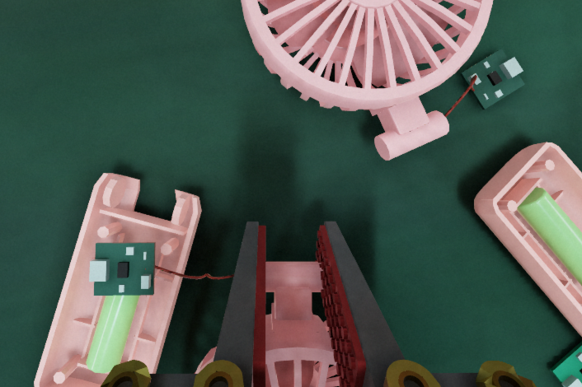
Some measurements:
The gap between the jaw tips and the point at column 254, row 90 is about 7.7 centimetres.
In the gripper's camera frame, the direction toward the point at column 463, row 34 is up.
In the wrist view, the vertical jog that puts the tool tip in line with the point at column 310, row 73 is 7.0 centimetres up.
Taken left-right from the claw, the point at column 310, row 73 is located 0.5 centimetres right.
